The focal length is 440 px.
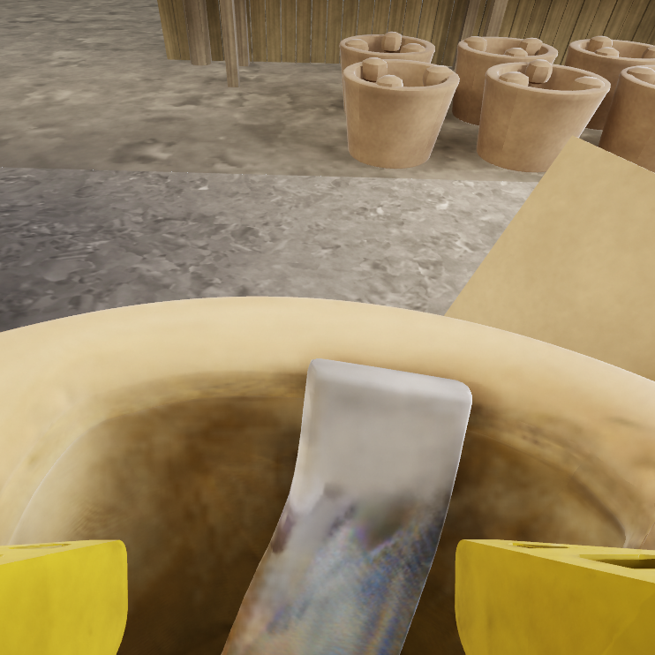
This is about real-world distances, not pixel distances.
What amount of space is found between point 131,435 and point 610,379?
0.125m

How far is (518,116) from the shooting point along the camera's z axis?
1069mm

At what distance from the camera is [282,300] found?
4.73 inches

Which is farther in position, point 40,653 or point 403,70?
point 403,70

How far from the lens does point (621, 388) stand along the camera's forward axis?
0.106m

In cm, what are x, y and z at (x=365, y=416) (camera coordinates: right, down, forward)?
(0.8, 2.0, 9.9)

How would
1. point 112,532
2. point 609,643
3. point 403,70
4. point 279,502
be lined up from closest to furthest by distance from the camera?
1. point 609,643
2. point 112,532
3. point 279,502
4. point 403,70

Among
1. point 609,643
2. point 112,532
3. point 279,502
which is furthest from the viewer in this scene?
point 279,502

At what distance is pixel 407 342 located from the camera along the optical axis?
11.5 centimetres

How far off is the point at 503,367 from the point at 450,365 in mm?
13

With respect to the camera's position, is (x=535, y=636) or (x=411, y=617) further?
(x=411, y=617)

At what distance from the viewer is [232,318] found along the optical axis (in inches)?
4.39

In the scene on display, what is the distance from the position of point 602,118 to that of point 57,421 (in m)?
1.684

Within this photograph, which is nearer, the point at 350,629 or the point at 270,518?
the point at 350,629

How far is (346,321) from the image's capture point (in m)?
0.117

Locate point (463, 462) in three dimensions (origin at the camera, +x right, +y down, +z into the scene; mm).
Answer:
(41, 41, 135)

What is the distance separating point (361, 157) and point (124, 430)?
1.142 meters

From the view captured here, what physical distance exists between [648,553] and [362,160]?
119.4 centimetres

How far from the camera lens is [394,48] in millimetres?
1388

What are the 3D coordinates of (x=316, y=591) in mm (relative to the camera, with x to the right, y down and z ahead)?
(-3, 69, 111)

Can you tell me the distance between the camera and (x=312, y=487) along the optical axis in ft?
0.339

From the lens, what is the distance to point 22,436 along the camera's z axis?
8.3 centimetres
